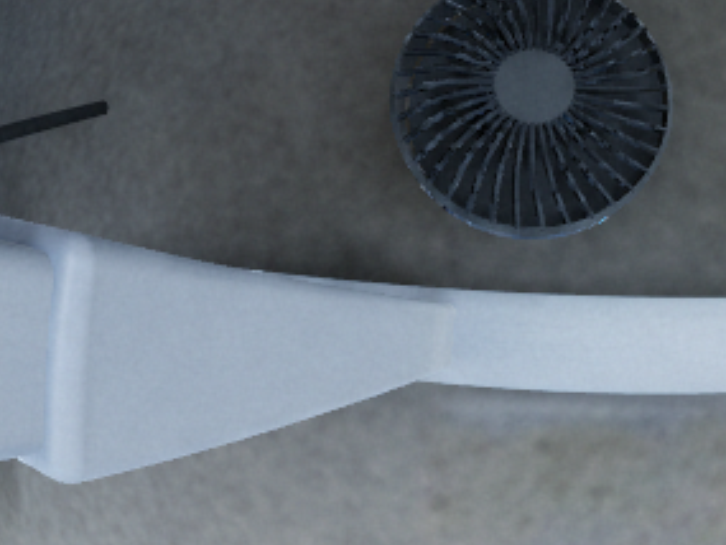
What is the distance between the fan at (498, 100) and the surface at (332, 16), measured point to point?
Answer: 23.7 centimeters.
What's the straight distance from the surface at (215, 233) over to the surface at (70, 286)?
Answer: 46.1 centimeters.
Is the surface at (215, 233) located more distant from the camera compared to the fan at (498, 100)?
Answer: Yes.
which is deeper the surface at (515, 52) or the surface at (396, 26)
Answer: The surface at (396, 26).
